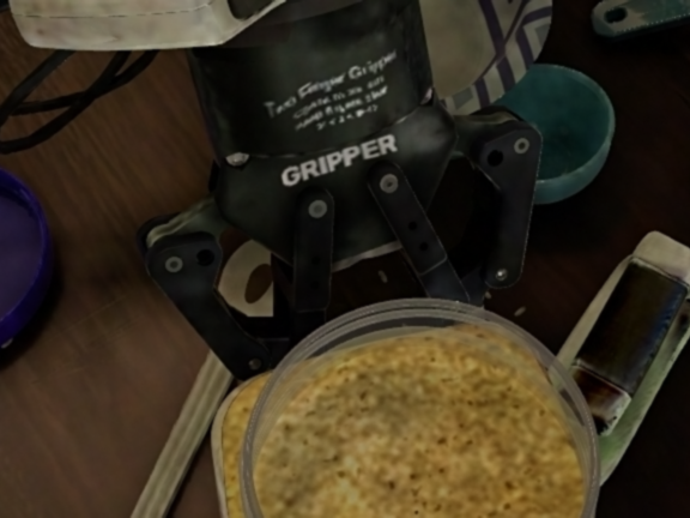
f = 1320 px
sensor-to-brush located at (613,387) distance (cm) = 43.6
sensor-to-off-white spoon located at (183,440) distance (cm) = 49.3
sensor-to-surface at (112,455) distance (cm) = 49.5
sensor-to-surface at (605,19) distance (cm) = 59.6
